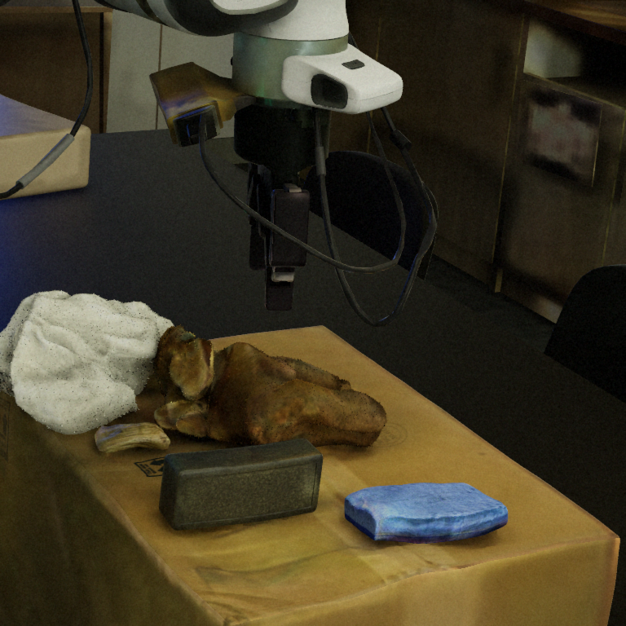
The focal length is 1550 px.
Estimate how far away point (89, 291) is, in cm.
233.9
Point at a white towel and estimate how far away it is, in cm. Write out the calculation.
Position in the image: (72, 371)
Opposite edges: (5, 328), (145, 386)
Apparent size = sqrt((145 - 5)**2 + (386 - 328)**2) = 152 px
Actual size ~ 13.5 cm
Depth = focal length * actual size / apparent size = 1550 * 13.5 / 152 = 137.7 cm
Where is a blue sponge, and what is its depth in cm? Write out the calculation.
Position in the image: (377, 506)
Opposite edges: (344, 513), (507, 513)
Apparent size = 507 - 344 = 163 px
Actual size ~ 12.4 cm
Depth = focal length * actual size / apparent size = 1550 * 12.4 / 163 = 117.9 cm
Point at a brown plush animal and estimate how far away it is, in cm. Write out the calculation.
Position in the image: (238, 379)
Opposite edges: (154, 372), (379, 433)
Apparent size = sqrt((379 - 154)**2 + (433 - 372)**2) = 233 px
Actual size ~ 20.3 cm
Depth = focal length * actual size / apparent size = 1550 * 20.3 / 233 = 135.0 cm
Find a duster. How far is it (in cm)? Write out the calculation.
Position in the image: (231, 472)
Opposite edges: (159, 493), (321, 475)
Apparent size = sqrt((321 - 159)**2 + (493 - 475)**2) = 163 px
Actual size ~ 12.6 cm
Depth = focal length * actual size / apparent size = 1550 * 12.6 / 163 = 119.8 cm
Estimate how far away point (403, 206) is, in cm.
286.4
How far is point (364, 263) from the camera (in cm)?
255.3
